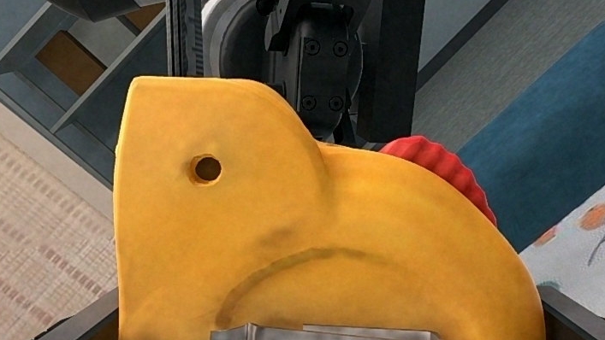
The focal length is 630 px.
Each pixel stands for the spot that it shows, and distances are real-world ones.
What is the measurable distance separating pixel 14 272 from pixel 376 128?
63.6cm

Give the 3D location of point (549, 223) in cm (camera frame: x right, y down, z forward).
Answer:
(21.9, 4.7, 54.9)

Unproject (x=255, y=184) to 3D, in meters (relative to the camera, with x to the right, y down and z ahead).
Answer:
(-0.007, 0.002, 0.087)

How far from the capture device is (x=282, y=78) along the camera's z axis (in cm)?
28.8

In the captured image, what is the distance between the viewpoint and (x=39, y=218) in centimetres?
82.5

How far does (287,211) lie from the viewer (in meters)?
0.088

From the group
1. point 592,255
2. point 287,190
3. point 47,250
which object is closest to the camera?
point 287,190

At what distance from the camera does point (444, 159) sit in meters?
0.096

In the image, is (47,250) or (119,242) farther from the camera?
(47,250)

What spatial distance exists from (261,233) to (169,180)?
1.5cm

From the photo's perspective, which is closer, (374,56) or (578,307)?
(578,307)

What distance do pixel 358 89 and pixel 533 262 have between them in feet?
0.836

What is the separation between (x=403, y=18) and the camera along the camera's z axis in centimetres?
34.3

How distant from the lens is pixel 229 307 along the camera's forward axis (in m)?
0.090

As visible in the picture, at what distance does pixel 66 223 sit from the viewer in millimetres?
835

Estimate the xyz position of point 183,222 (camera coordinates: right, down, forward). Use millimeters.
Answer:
(-17, 7, 88)

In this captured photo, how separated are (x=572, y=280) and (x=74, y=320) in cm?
45.6

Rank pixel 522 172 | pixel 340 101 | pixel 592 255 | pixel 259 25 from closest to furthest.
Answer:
pixel 340 101 → pixel 259 25 → pixel 592 255 → pixel 522 172

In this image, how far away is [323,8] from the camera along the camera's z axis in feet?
0.867

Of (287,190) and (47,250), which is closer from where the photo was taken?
(287,190)

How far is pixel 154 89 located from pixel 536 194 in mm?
568

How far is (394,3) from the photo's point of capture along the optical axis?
0.340 m
